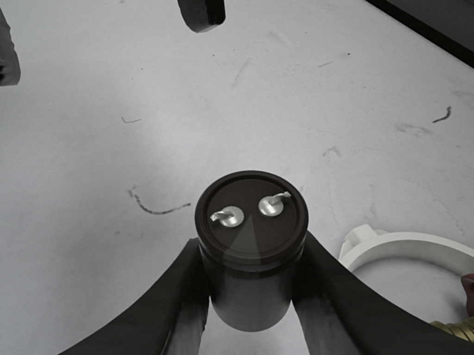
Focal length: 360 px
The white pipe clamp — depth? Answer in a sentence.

The white pipe clamp sits about 20.7 cm away.

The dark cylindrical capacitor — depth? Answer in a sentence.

The dark cylindrical capacitor sits about 8.1 cm away.

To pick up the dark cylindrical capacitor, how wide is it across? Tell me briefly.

Approximately 2.7 cm.

